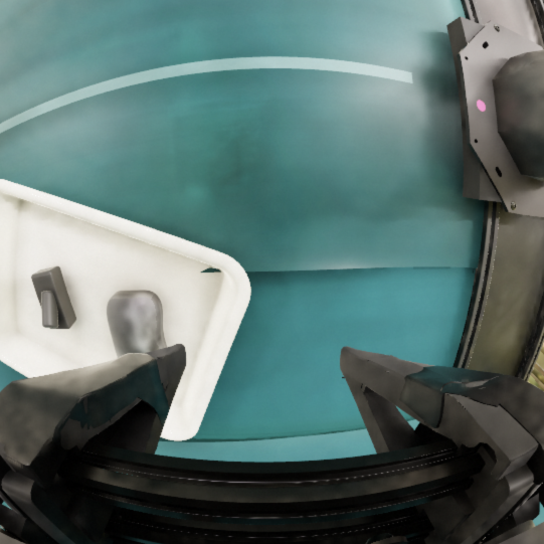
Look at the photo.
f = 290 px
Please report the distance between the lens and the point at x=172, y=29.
18.8 centimeters
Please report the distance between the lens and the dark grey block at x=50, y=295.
23.0 centimeters
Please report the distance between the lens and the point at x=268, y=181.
23.8 centimeters
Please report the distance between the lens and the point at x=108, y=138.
21.6 centimeters
